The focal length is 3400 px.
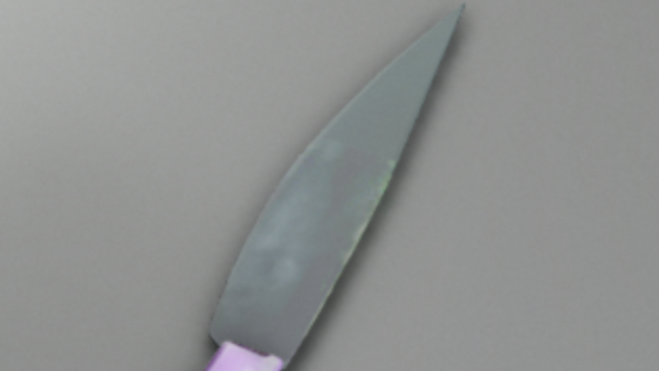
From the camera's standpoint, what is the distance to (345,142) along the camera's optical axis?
48.10 inches

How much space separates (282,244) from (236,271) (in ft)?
0.063

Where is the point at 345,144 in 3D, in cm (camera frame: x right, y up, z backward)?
(0.6, 1.5, -122.1)

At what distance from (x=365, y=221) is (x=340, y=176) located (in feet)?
0.068

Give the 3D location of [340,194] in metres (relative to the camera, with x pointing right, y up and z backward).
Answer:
(0.004, -0.003, -1.211)

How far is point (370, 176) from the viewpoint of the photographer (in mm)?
1215

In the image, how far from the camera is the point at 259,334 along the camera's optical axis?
1.184m

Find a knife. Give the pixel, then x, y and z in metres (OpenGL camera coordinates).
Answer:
(251, 332), at (-0.027, -0.051, -1.184)

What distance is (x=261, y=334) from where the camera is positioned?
46.61 inches

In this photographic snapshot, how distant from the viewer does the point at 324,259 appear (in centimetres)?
119.8

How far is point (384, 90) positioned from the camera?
48.53 inches

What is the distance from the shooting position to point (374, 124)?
48.25 inches

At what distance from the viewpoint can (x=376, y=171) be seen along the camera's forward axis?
47.87 inches
